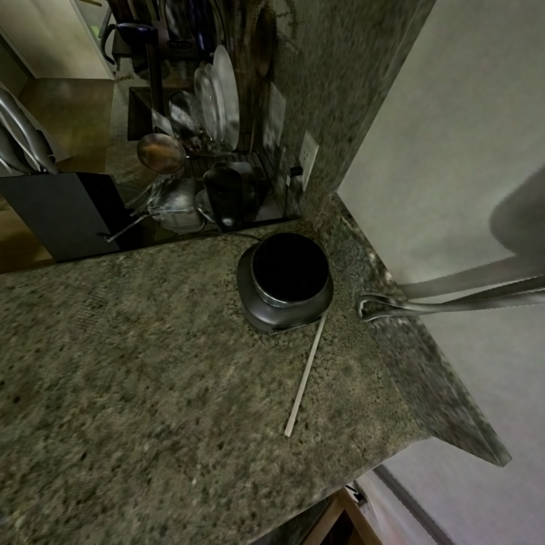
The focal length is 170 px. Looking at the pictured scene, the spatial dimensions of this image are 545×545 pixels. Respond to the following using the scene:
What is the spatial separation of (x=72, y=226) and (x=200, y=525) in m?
0.561

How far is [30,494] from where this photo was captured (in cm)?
21.3

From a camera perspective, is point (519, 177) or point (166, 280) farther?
point (166, 280)

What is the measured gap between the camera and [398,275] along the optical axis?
0.910 ft

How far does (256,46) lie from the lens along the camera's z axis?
1.517ft

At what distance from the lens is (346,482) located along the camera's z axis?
25.0 centimetres

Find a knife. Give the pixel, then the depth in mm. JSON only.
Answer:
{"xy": [35, 147], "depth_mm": 286}

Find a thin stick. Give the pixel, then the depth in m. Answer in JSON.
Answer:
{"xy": [302, 386], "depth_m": 0.291}

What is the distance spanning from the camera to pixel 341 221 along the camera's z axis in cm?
34.4

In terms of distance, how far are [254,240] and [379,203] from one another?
0.877 feet

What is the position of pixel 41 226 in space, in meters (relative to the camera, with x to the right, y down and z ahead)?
(-0.474, -0.095, 0.342)

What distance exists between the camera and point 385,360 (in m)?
0.322

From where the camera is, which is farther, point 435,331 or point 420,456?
point 420,456

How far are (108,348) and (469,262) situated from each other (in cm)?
53.9

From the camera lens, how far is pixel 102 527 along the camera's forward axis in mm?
208

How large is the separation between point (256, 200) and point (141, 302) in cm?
43.9

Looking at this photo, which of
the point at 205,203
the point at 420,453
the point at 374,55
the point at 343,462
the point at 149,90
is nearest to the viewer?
the point at 374,55

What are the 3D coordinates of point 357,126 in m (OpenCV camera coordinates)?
(0.134, -0.231, 0.263)

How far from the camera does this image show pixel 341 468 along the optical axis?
0.255 metres
